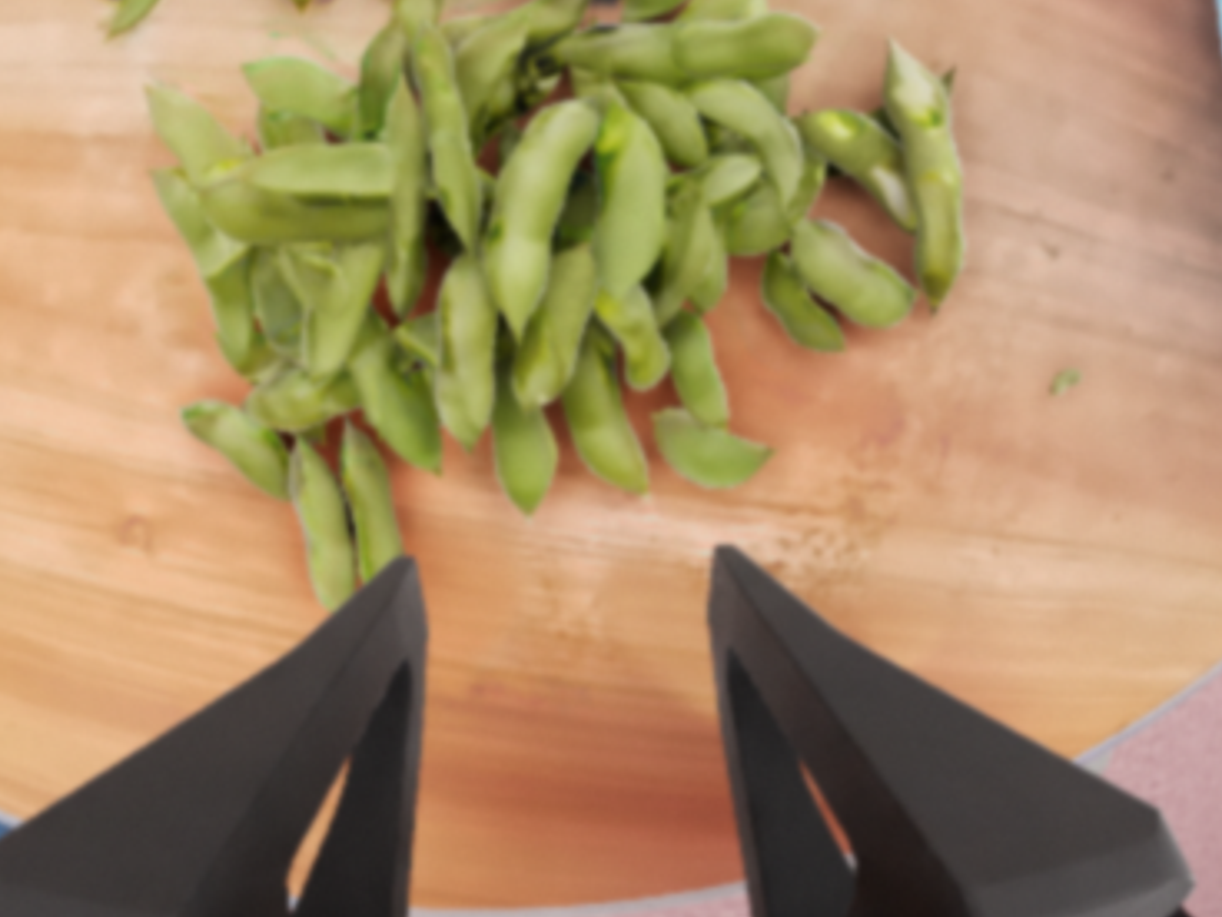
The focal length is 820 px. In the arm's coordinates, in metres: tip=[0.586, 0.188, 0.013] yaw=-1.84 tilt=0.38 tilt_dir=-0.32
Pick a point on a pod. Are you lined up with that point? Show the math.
Pod: pixel (244, 453)
Going straight down, the gripper lands at: (559, 474)
Offset right in the image ≈ -0.070 m
Offset up in the image ≈ 0.010 m
Image right, in the arm's axes = (cos(yaw), sin(yaw)) = (cos(-1.84), sin(-1.84)) = (-0.266, -0.964)
Image up, in the arm's axes = (-sin(yaw), cos(yaw)) = (0.964, -0.266)
Move = offset right * image right + offset up * image up = -0.070 * (-0.266, -0.964) + 0.010 * (0.964, -0.266) = (0.028, 0.065) m
New position = tip + move = (0.586, 0.188) + (0.028, 0.065) = (0.614, 0.253) m
Distance to move = sqrt(0.028^2 + 0.065^2) = 0.071 m
Lined up (within 0.02 m)? 0.071 >= 0.02, so no
